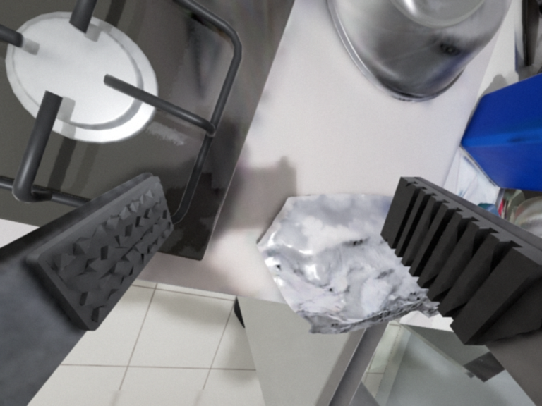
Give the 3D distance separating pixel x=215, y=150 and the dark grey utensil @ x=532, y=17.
Roughly 575 millimeters
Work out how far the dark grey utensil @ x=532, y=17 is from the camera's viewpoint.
Roughly 324 millimeters
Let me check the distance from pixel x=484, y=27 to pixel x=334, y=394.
Roughly 598 millimeters
